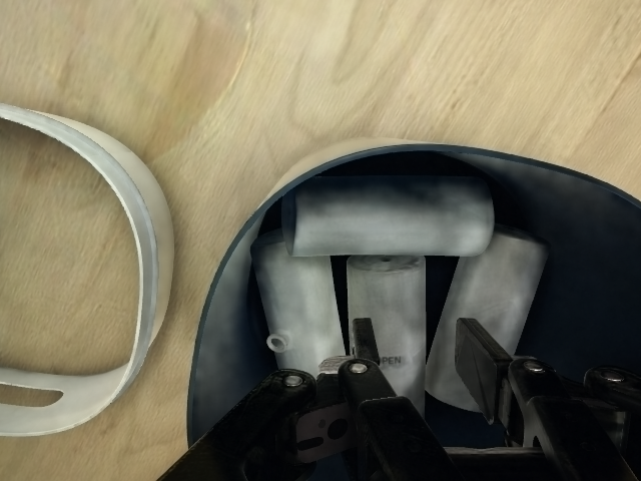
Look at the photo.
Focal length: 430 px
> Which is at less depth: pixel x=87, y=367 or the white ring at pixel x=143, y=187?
the white ring at pixel x=143, y=187
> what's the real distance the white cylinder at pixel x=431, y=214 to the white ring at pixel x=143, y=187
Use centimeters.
~11.3 centimeters
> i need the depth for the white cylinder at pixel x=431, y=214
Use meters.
~0.159 meters
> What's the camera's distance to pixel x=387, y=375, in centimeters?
~17.9 centimeters
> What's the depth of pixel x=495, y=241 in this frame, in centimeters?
~17.1 centimeters
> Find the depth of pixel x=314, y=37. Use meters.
~0.179 meters
